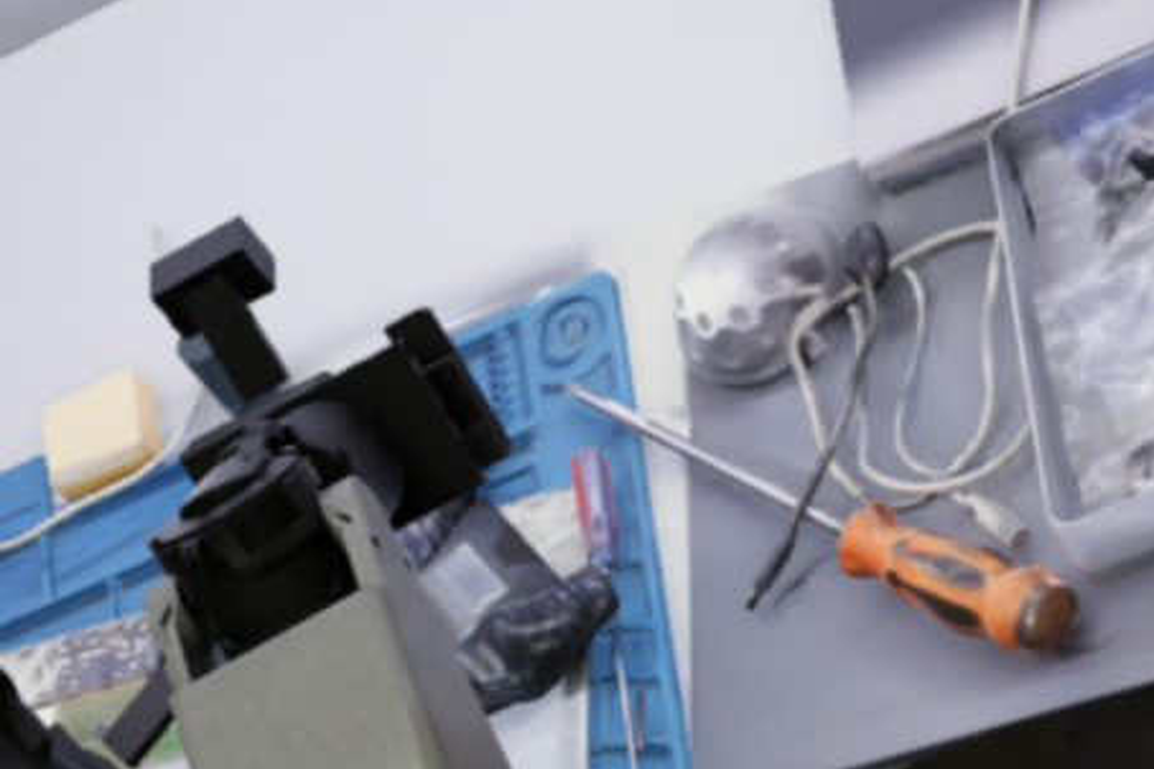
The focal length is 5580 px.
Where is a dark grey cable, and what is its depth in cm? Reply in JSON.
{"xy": [862, 248], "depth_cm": 238.3}
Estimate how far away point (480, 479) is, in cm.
216.7
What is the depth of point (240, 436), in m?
2.173
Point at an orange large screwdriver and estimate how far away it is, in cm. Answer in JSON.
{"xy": [997, 589], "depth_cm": 224.5}
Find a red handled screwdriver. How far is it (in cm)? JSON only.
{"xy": [587, 495], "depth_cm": 239.6}
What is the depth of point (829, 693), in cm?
231.2
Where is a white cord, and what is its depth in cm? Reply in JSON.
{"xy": [974, 477], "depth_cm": 230.9}
